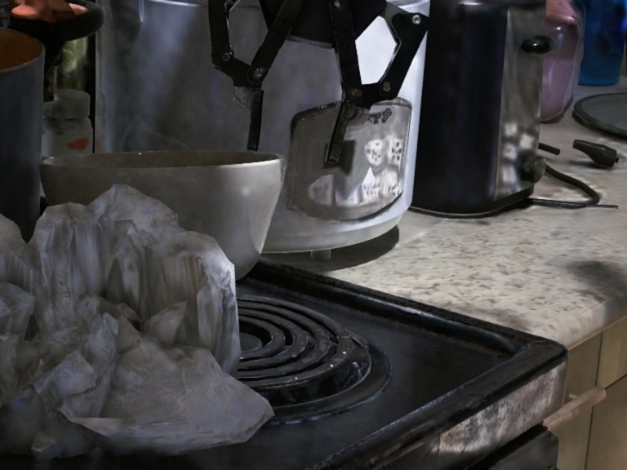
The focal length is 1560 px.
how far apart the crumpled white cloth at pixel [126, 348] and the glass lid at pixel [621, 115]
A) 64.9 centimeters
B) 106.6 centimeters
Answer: B
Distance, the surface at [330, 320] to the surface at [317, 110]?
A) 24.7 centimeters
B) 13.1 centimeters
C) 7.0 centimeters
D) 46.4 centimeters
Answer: A
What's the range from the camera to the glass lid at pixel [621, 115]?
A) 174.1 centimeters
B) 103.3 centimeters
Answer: A
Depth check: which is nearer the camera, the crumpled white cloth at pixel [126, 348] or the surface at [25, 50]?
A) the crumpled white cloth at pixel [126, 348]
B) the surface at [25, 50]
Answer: A
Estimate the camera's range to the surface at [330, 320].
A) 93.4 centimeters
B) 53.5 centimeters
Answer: A
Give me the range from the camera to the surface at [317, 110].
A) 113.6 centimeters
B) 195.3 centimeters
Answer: A
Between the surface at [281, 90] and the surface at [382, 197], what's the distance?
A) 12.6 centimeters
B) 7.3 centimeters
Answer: A
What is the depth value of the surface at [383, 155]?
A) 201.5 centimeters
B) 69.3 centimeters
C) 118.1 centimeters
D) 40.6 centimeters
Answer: C
